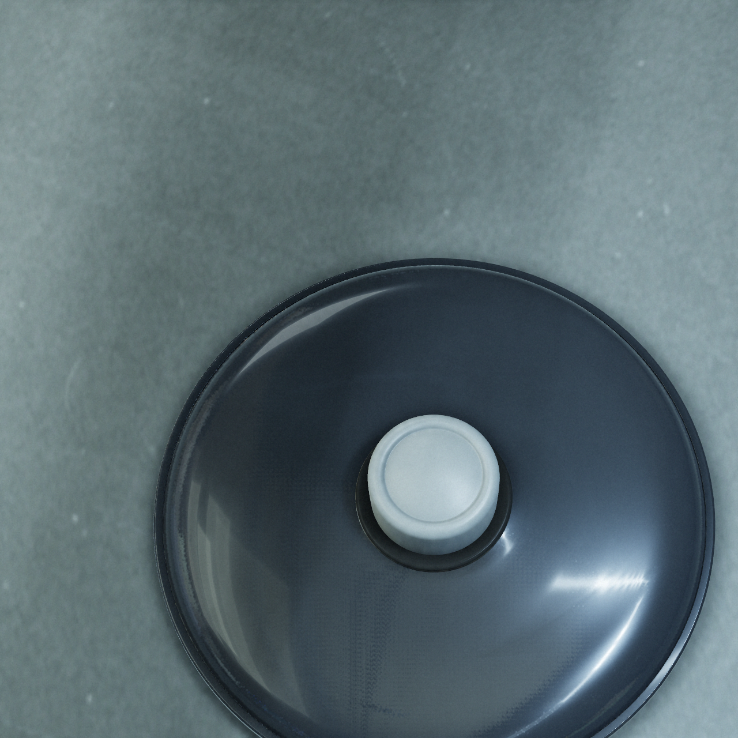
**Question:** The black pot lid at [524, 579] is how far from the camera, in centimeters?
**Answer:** approximately 43.8 centimeters

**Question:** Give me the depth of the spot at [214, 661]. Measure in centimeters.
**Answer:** approximately 44.0 centimeters

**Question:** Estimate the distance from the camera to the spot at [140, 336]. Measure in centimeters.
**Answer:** approximately 47.5 centimeters

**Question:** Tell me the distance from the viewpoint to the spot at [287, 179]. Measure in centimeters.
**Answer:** approximately 48.9 centimeters

